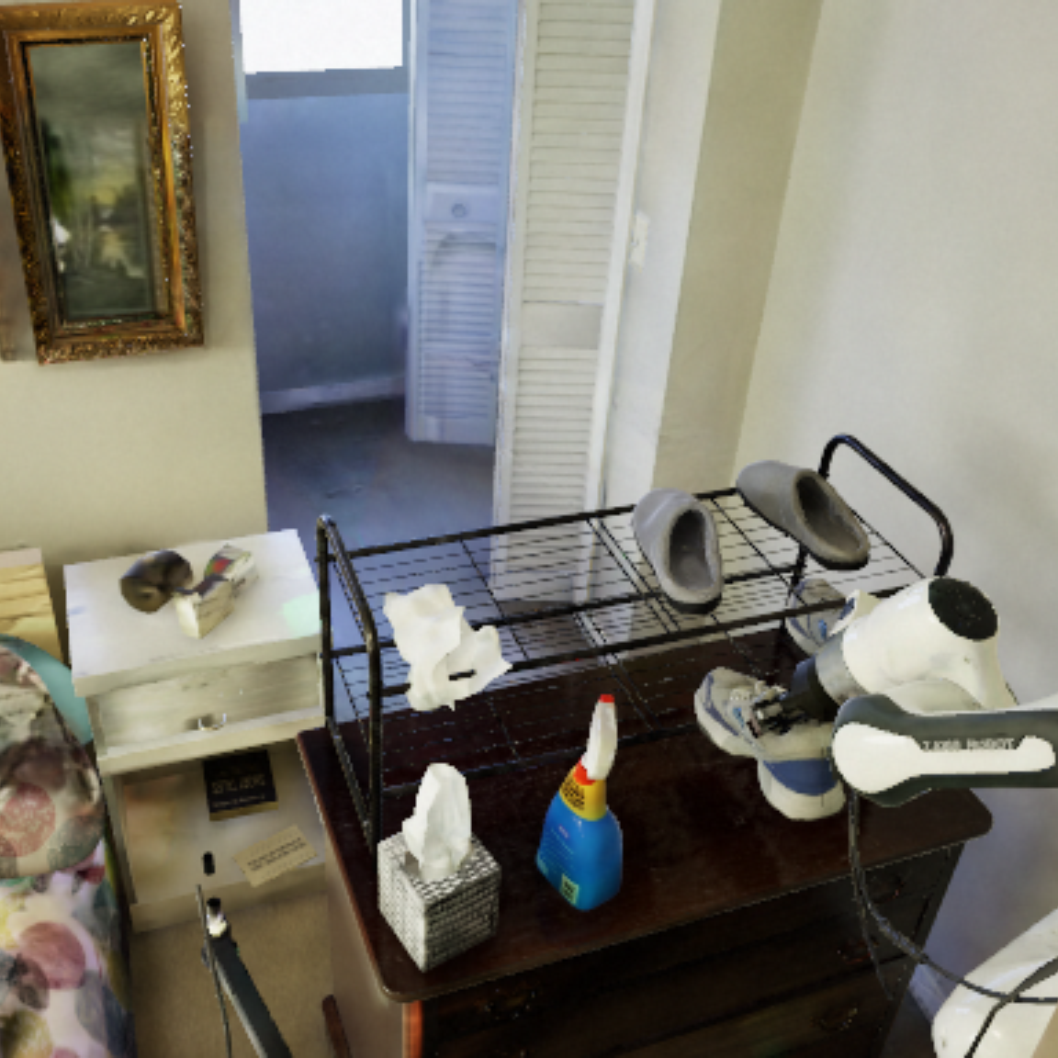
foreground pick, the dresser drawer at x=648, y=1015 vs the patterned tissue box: patterned tissue box
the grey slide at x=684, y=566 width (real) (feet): 0.3
